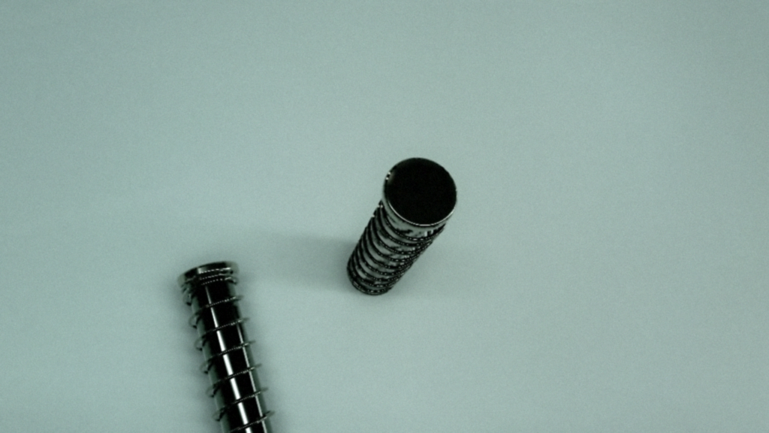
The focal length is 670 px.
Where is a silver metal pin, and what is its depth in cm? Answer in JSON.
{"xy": [429, 187], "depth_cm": 14.2}
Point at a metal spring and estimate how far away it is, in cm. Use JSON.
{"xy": [183, 295], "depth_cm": 17.0}
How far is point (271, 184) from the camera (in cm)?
19.9
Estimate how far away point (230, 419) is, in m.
0.162
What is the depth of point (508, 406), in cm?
19.0
